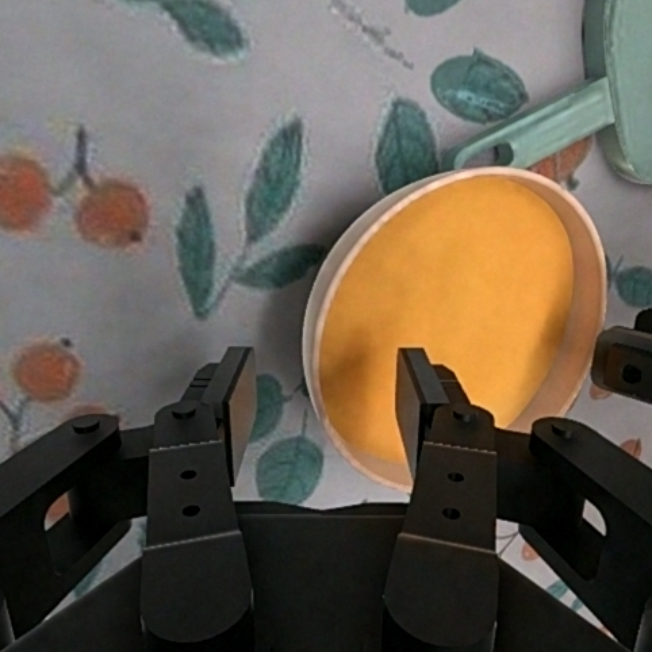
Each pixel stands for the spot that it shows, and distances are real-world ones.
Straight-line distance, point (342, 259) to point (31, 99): 4 inches.
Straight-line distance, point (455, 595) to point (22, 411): 7 inches.
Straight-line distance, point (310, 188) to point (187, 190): 2 inches.
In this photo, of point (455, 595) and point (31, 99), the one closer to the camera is point (455, 595).
